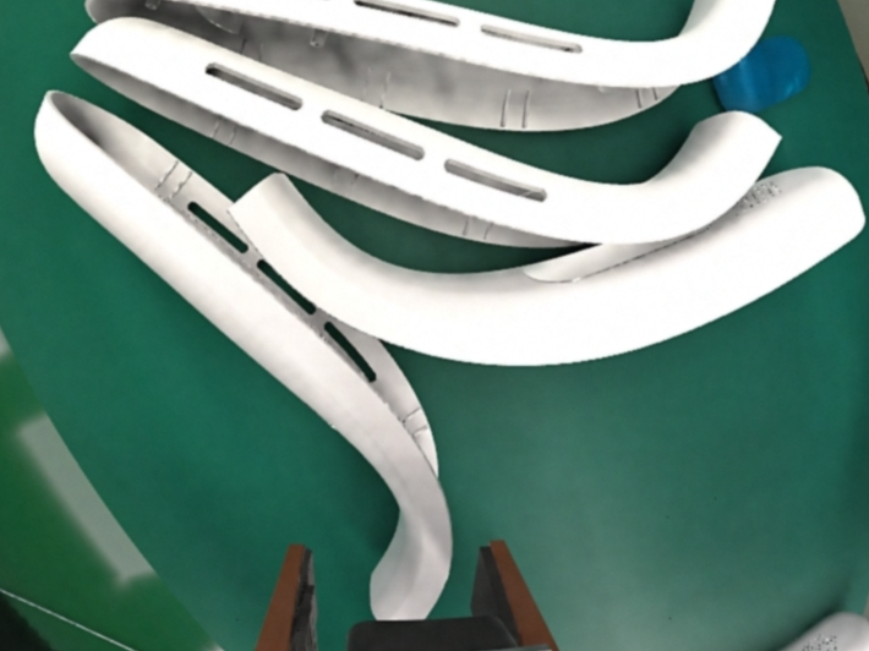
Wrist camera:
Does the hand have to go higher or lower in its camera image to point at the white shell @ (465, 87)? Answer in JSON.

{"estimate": "up"}

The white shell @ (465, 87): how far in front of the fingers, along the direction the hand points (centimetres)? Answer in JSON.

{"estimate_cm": 4.6}

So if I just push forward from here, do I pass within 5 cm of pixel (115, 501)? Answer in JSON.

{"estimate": false}

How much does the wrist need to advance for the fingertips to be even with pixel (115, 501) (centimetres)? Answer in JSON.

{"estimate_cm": 5.3}

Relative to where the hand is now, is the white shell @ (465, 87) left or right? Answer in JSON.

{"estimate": "right"}

